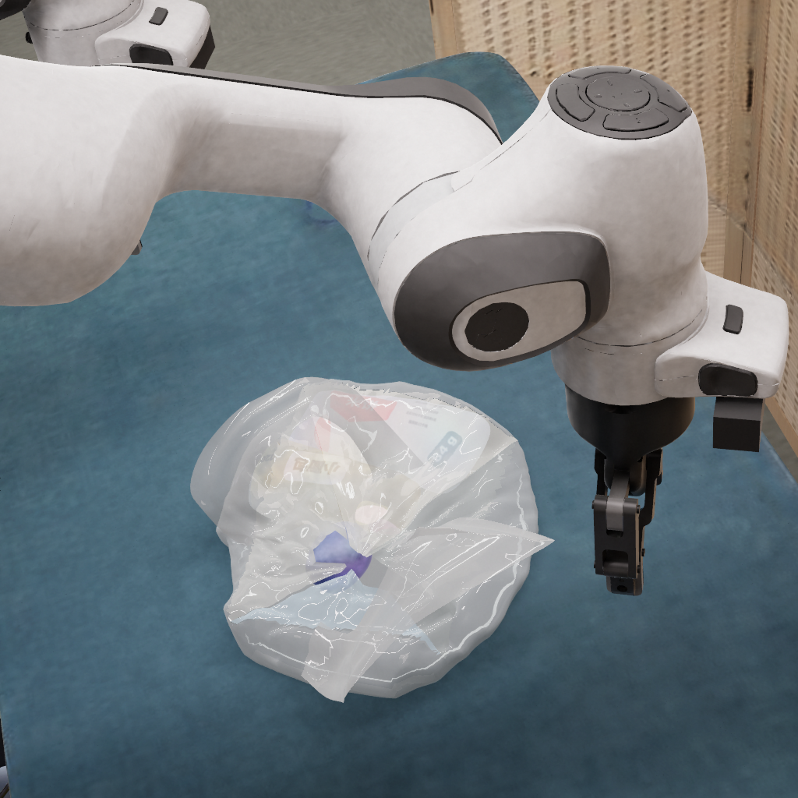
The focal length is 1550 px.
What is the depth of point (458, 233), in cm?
75.2
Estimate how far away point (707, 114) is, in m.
2.115
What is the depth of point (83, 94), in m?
0.677
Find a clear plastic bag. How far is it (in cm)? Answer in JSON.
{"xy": [425, 548], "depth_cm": 118.0}
